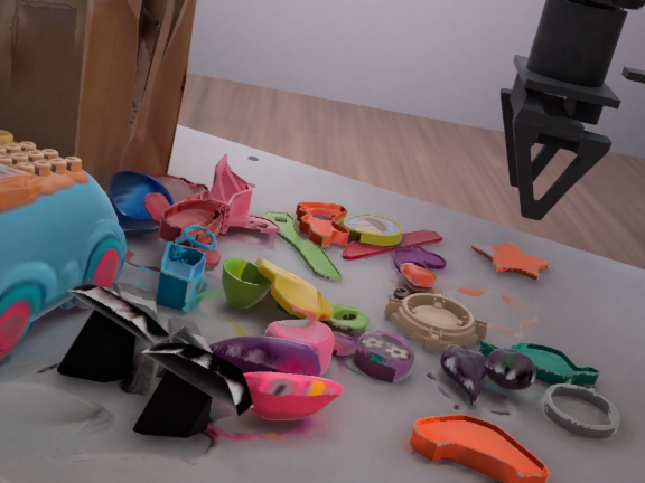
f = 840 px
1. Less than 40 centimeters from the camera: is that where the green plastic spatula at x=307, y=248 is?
no
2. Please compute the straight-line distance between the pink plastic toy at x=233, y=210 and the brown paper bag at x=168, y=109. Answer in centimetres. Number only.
9.8
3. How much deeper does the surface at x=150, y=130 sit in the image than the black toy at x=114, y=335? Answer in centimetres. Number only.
21.9
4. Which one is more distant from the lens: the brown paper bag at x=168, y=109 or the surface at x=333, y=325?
brown paper bag at x=168, y=109
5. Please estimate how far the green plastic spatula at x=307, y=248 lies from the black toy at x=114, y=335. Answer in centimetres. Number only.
21.7
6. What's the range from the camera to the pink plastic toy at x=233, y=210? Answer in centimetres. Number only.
61.1
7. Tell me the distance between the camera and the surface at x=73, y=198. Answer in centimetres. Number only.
44.0
